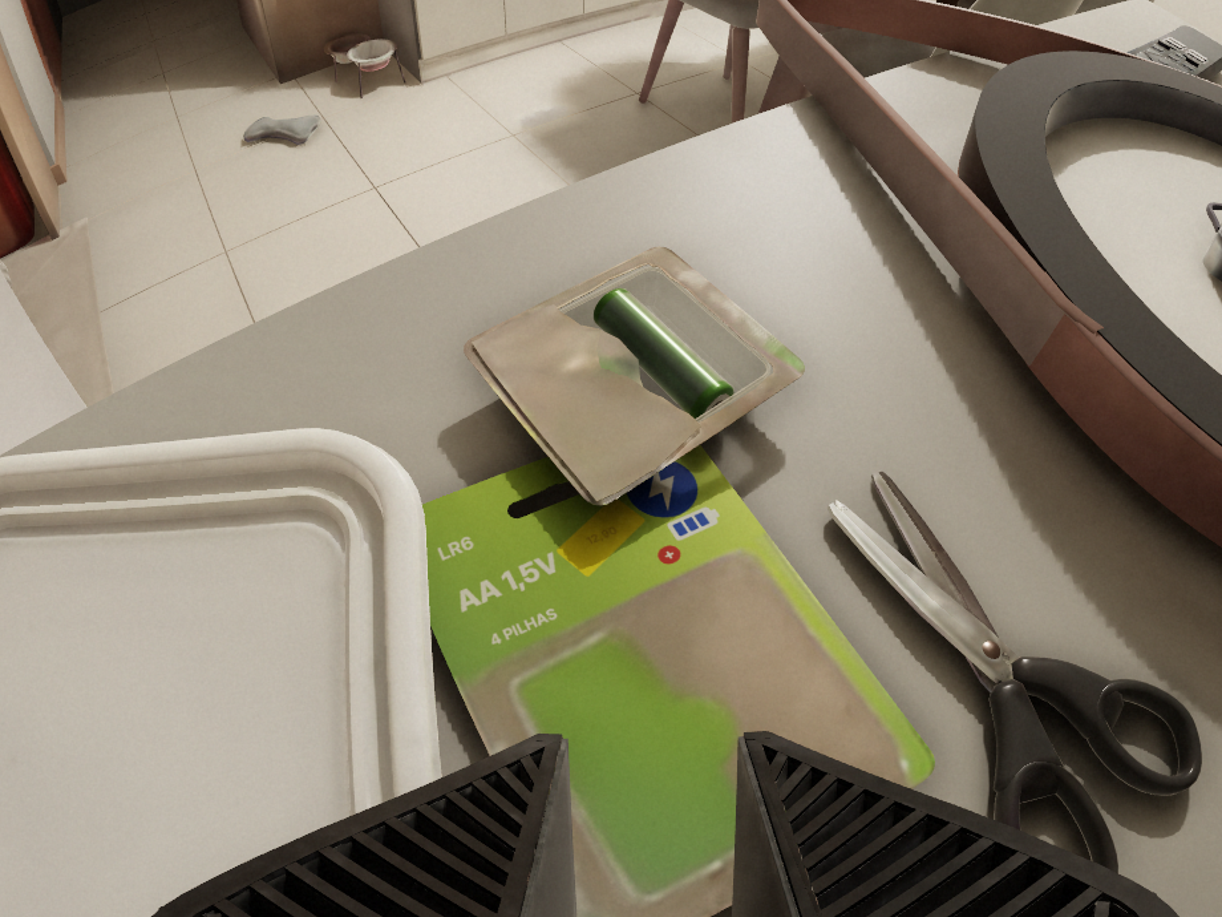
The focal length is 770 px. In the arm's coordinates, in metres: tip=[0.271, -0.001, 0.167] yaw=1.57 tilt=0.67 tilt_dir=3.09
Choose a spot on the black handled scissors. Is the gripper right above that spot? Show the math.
Black handled scissors: at (1015, 771)
Spot straight below the gripper: (631, 877)
Offset right in the image ~ 0.088 m
Offset up in the image ~ 0.016 m
Image right, in the arm's axes = (cos(yaw), sin(yaw)) = (cos(1.57), sin(1.57)) = (0.001, 1.000)
Image up, in the arm's axes = (-sin(yaw), cos(yaw)) = (-1.000, 0.001)
Move = offset right * image right + offset up * image up = 0.088 * (0.001, 1.000) + 0.016 * (-1.000, 0.001) = (-0.016, 0.088) m
Goal = tip + move = (0.271, -0.001) + (-0.016, 0.088) = (0.255, 0.087) m
Distance to move = sqrt((-0.016)**2 + 0.088**2) = 0.089 m
Lined up (within 0.02 m)? 0.089 >= 0.02, so no
